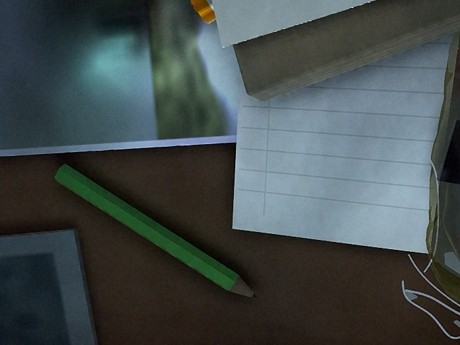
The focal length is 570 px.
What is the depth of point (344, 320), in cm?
21.6
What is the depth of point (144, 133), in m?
0.20
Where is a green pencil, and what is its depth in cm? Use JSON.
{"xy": [69, 177], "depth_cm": 21.3}
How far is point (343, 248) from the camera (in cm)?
21.0
